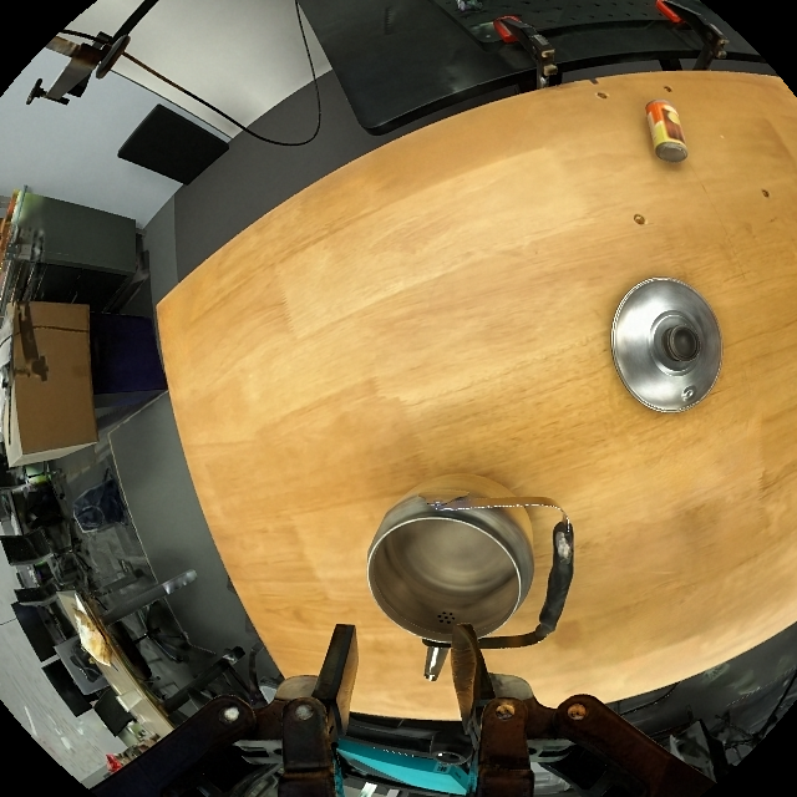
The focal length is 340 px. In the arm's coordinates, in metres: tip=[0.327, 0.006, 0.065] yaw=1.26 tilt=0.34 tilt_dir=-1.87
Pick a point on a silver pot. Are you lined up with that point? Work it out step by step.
Silver pot: at (425, 553)
Spot straight below the gripper: (469, 500)
Offset right in the picture: about -0.034 m
Offset up in the picture: about -0.052 m
Picture right, in the arm's axes = (cos(yaw), sin(yaw)) = (cos(1.26), sin(1.26)) = (0.306, 0.952)
Picture up, in the arm's axes = (-sin(yaw), cos(yaw)) = (-0.952, 0.306)
Move = offset right * picture right + offset up * picture up = -0.034 * (0.306, 0.952) + (-0.052) * (-0.952, 0.306) = (0.039, -0.048) m
New position = tip + move = (0.327, 0.006) + (0.039, -0.048) = (0.366, -0.042) m
Distance to move = sqrt(0.039^2 + (-0.048)^2) = 0.062 m
Lined up (within 0.02 m)? 0.062 >= 0.02, so no
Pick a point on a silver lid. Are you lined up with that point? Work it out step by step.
Silver lid: at (670, 334)
Spot straight below the gripper: (469, 500)
Offset right in the picture: about 0.134 m
Offset up in the picture: about 0.124 m
Picture right, in the arm's axes = (cos(yaw), sin(yaw)) = (cos(1.26), sin(1.26)) = (0.306, 0.952)
Picture up, in the arm's axes = (-sin(yaw), cos(yaw)) = (-0.952, 0.306)
Move = offset right * picture right + offset up * picture up = 0.134 * (0.306, 0.952) + 0.124 * (-0.952, 0.306) = (-0.077, 0.166) m
New position = tip + move = (0.327, 0.006) + (-0.077, 0.166) = (0.250, 0.172) m
Distance to move = sqrt((-0.077)^2 + 0.166^2) = 0.183 m
Lined up (within 0.02 m)? 0.183 >= 0.02, so no
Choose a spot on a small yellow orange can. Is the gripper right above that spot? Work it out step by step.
Small yellow orange can: at (669, 136)
Spot straight below the gripper: (469, 500)
Offset right in the picture: about 0.167 m
Offset up in the picture: about 0.282 m
Picture right, in the arm's axes = (cos(yaw), sin(yaw)) = (cos(1.26), sin(1.26)) = (0.306, 0.952)
Picture up, in the arm's axes = (-sin(yaw), cos(yaw)) = (-0.952, 0.306)
Move = offset right * picture right + offset up * picture up = 0.167 * (0.306, 0.952) + 0.282 * (-0.952, 0.306) = (-0.217, 0.245) m
New position = tip + move = (0.327, 0.006) + (-0.217, 0.245) = (0.110, 0.251) m
Distance to move = sqrt((-0.217)^2 + 0.245^2) = 0.327 m
Lined up (within 0.02 m)? 0.327 >= 0.02, so no
